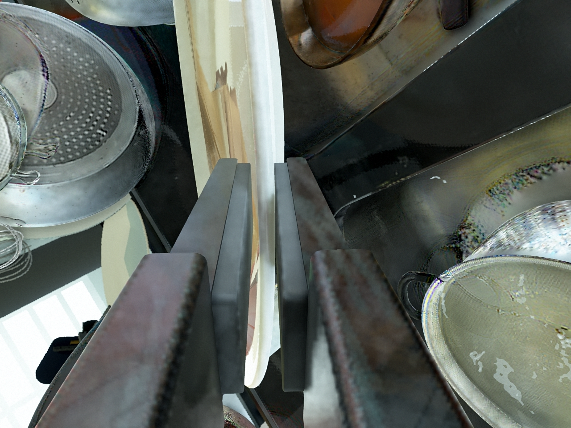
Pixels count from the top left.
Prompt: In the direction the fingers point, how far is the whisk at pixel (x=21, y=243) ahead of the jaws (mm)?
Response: 233mm

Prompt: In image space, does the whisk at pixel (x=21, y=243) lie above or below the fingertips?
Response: below

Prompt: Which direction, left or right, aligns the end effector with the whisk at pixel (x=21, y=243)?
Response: left

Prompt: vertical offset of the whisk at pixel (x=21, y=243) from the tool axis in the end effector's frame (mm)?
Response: 149mm down

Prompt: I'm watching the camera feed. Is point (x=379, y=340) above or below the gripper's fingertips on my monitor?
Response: below

